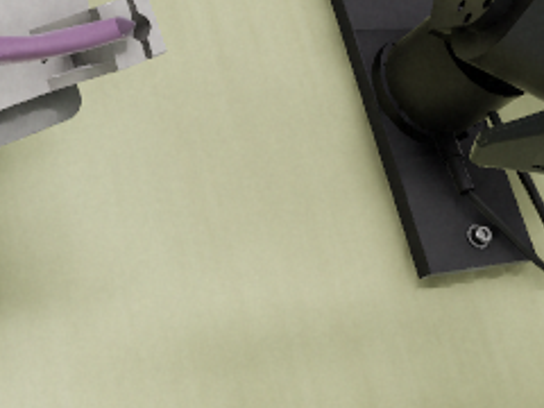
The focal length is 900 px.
Q: I'd like the distance from the camera to the point at [193, 406]. [cm] Return JSON.
A: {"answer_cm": 42}
Q: I'd like the distance from the camera to the point at [227, 114]. [cm] Return JSON.
A: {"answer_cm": 49}
Q: I'd like the distance from the camera to the point at [234, 393]. [cm] Return JSON.
A: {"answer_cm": 44}
Q: I'd like the distance from the camera to the point at [329, 221]. [cm] Return JSON.
A: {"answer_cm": 49}
Q: I'd like the distance from the camera to the point at [357, 37]. [cm] Return JSON.
A: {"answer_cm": 53}
Q: I'd like the distance from the camera to the point at [202, 73]. [cm] Return JSON.
A: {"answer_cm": 49}
